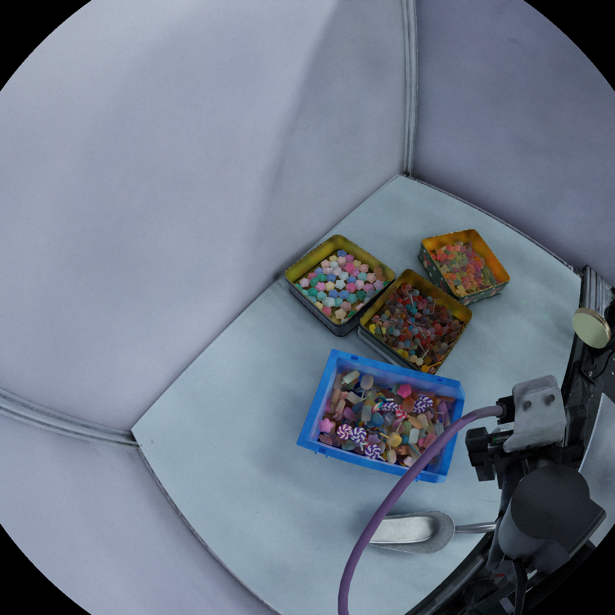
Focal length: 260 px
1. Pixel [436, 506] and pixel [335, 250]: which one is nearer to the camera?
Pixel [436, 506], it seems.
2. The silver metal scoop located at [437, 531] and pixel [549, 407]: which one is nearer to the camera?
Pixel [549, 407], it seems.
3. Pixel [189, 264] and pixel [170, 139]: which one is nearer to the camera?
Pixel [170, 139], it seems.
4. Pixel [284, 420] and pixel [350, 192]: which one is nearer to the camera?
Pixel [284, 420], it seems.
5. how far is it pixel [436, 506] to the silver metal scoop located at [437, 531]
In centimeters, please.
I get 5.1 centimeters.
